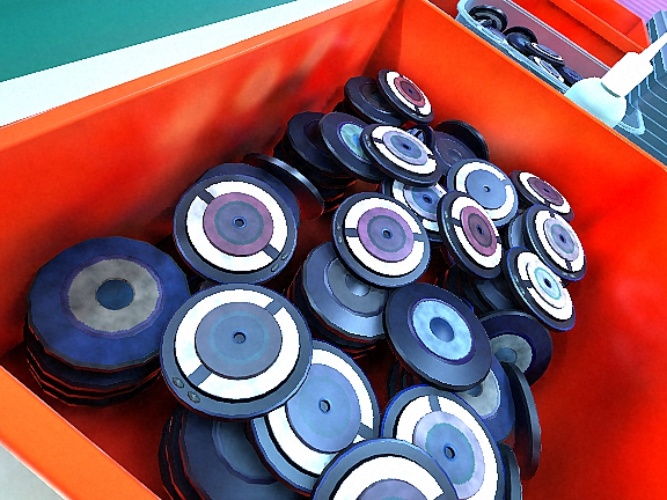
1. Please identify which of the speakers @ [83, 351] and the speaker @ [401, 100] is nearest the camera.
The speakers
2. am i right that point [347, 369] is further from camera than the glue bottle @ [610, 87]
No
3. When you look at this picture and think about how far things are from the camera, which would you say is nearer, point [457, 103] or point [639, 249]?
Point [639, 249]
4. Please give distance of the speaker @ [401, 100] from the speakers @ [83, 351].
Roughly 236 mm
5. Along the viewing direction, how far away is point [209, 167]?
Roughly 196 mm
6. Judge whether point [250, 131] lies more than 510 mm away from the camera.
No
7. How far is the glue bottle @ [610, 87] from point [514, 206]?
Roughly 198 mm
